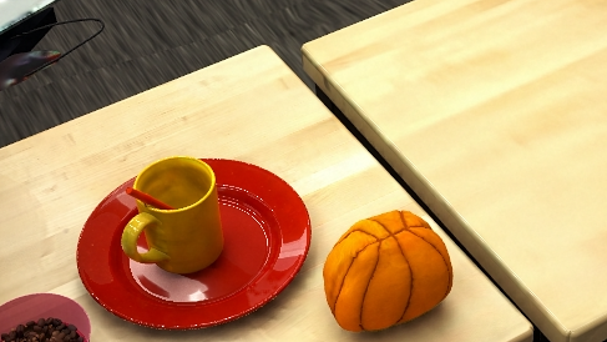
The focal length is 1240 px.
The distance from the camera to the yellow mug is 4.3 ft.
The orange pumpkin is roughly 0.4 ft across.
